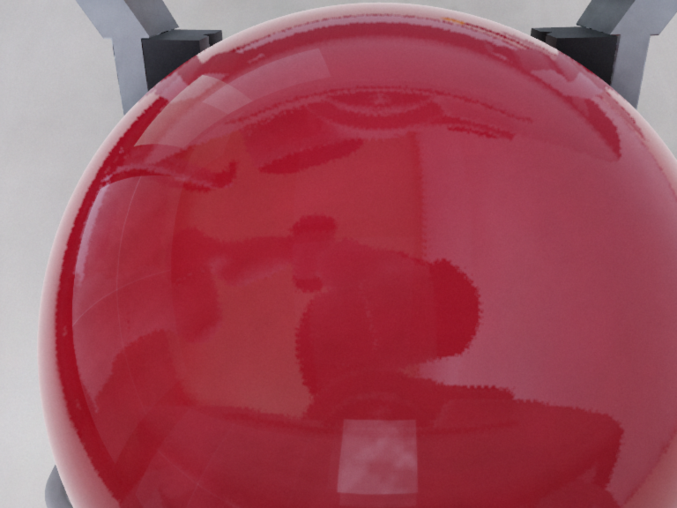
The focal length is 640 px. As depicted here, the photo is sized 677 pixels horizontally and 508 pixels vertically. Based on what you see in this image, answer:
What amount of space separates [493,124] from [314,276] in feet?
0.076

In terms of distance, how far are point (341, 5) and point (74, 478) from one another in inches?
2.51

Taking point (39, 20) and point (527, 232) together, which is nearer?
point (527, 232)

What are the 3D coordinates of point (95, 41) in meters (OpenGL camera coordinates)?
(-0.096, 0.084, -0.253)

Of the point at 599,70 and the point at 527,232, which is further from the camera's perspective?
the point at 599,70

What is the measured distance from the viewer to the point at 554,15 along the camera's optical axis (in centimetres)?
25.2

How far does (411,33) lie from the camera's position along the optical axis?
71mm

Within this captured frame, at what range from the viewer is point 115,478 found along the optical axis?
0.061 meters

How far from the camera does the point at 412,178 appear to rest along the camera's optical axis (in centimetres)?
5.8

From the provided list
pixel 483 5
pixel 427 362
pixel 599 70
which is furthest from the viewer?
pixel 483 5

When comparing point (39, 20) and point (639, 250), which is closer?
point (639, 250)

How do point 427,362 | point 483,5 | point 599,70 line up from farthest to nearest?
1. point 483,5
2. point 599,70
3. point 427,362

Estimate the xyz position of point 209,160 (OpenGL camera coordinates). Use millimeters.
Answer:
(-13, 9, -63)

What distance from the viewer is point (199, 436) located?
56mm

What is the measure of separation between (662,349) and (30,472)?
159 mm

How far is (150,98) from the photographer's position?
0.077m

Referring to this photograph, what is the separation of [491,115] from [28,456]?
156mm

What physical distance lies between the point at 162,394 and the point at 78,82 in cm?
21.5

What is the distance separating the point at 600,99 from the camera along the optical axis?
0.232 feet

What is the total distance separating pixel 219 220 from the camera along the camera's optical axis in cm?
5.9

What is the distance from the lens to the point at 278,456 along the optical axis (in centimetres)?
5.4

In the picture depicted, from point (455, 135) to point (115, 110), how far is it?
19.9 centimetres

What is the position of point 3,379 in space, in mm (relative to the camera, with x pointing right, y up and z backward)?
(-94, -35, -178)
